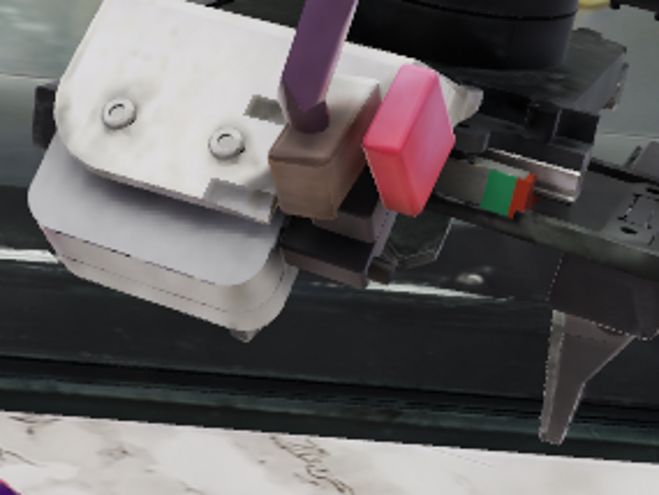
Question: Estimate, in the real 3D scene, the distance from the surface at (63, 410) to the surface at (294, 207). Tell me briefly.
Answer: ~38.4 cm

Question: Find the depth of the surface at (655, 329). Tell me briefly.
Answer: Its depth is about 30.9 cm.

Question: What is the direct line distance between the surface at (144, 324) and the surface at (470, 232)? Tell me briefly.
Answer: About 16.3 cm apart.

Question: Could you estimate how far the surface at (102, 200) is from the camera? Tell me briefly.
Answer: About 27.5 cm.

